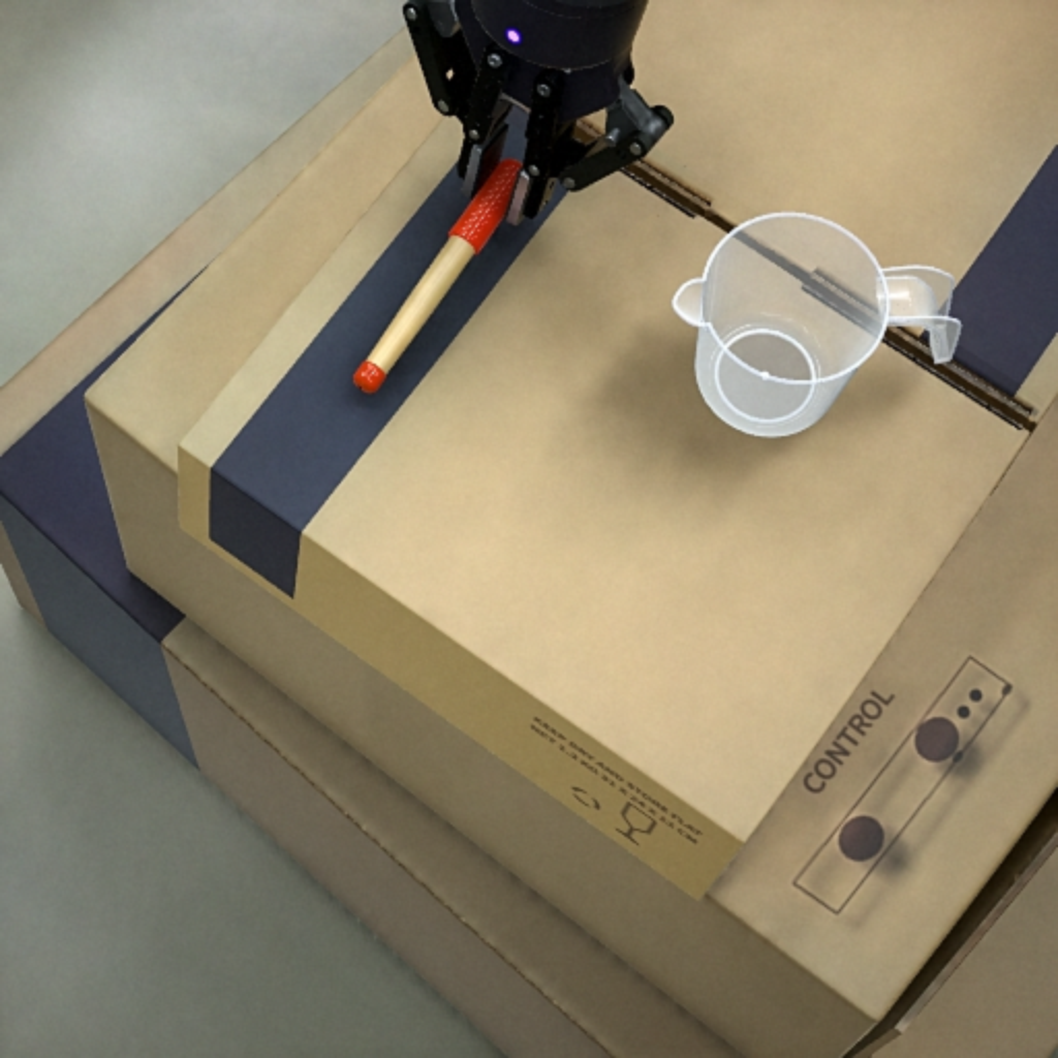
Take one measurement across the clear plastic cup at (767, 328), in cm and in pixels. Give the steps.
True size ~ 10.2 cm
Edges: (694, 363), (900, 266)
Size in pixels = sqrt((900 - 694)**2 + (363 - 266)**2) = 228 px
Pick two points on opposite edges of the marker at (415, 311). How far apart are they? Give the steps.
True size ~ 8.6 cm
Edges: (361, 388), (465, 240)
Size in pixels = sqrt((465 - 361)**2 + (388 - 240)**2) = 181 px
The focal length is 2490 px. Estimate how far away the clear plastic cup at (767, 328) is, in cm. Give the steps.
Depth = focal length * true size / size in pixels = 2490 * 10.2 / 228 = 111.4 cm
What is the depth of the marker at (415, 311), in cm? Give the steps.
Depth = focal length * true size / size in pixels = 2490 * 8.6 / 181 = 118.3 cm
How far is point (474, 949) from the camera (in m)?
1.492
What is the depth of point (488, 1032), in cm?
173.0
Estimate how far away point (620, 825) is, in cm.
116.9
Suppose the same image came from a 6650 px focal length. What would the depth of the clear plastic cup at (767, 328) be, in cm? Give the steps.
Depth = focal length * true size / size in pixels = 6650 * 10.2 / 228 = 297.5 cm
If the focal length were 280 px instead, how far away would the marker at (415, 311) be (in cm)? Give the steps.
Depth = focal length * true size / size in pixels = 280 * 8.6 / 181 = 13.3 cm
